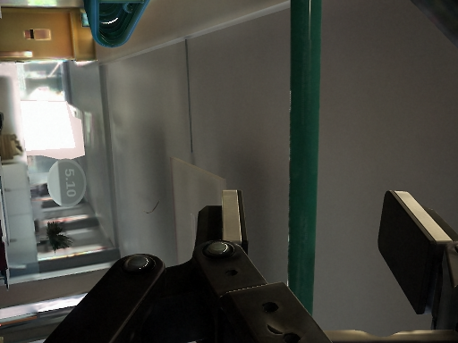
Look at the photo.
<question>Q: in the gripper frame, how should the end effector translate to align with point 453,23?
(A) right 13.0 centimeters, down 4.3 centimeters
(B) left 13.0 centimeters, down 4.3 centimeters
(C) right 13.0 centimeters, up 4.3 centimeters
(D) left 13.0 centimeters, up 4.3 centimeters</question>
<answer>C</answer>
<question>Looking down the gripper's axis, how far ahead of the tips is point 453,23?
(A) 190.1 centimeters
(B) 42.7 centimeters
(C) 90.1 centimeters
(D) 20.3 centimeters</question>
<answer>D</answer>
